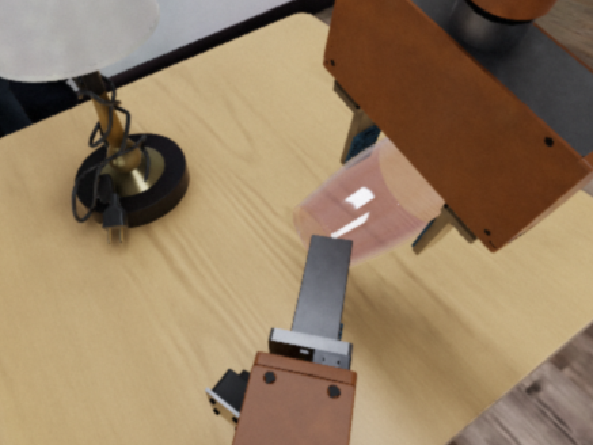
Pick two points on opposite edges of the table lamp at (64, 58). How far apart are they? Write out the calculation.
True size ≈ 12.8 cm
Edges: (9, 80), (158, 23)
Apparent size = sqrt((158 - 9)^2 + (80 - 23)^2) = 160 px
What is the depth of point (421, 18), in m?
0.23
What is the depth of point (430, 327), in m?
0.44
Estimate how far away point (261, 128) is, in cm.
64.8
